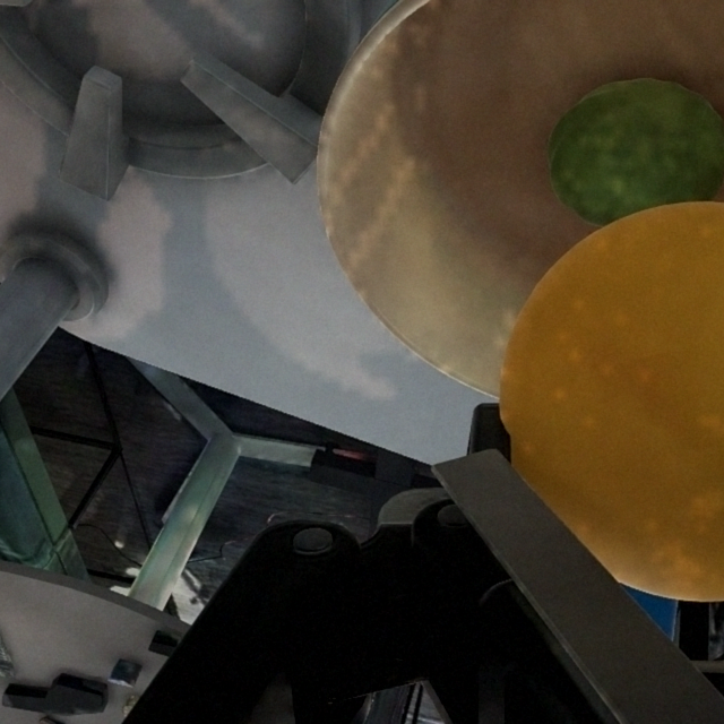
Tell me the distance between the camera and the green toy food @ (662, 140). approx. 22.1 centimeters
